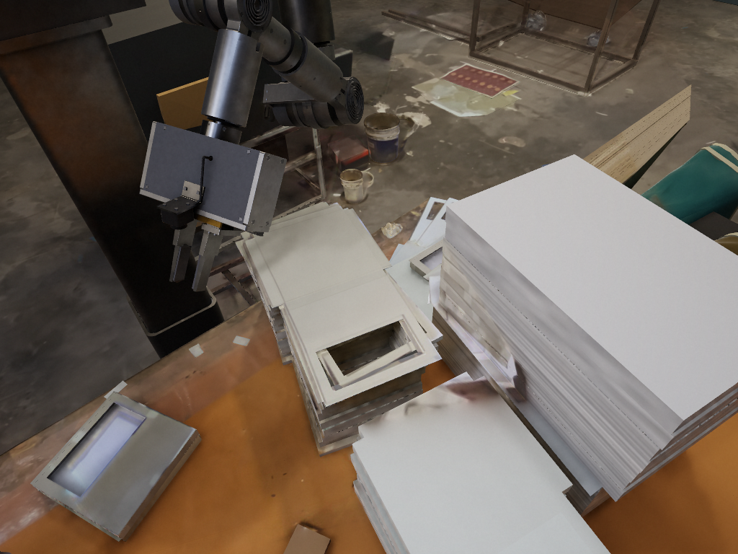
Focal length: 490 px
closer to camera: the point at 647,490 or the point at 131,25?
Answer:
The point at 647,490.
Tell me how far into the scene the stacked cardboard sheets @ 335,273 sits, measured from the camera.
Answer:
Roughly 60.6 centimetres.
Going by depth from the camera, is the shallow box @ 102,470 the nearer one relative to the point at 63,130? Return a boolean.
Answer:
True
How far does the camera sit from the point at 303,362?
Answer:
Roughly 51.9 centimetres.
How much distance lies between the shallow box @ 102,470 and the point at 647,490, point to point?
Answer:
Roughly 62.6 centimetres.
